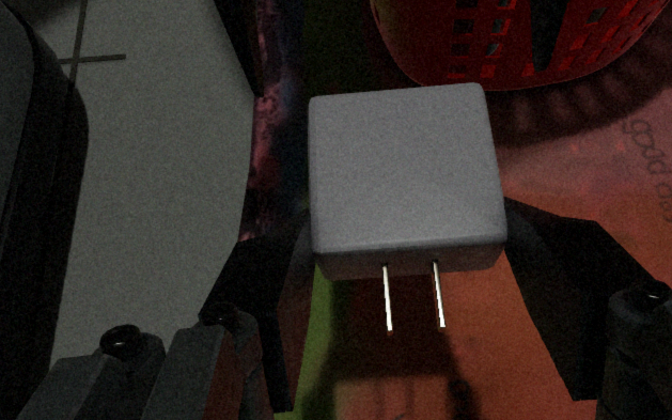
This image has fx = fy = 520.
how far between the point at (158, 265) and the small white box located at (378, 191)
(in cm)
Around 46.4 cm
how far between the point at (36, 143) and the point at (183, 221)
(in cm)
Around 15.3 cm
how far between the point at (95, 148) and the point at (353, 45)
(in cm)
Around 41.5 cm
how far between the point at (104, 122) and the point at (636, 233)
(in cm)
Around 57.0 cm
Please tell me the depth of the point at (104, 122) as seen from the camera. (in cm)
Around 61.7 cm
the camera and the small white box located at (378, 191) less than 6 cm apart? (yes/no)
No
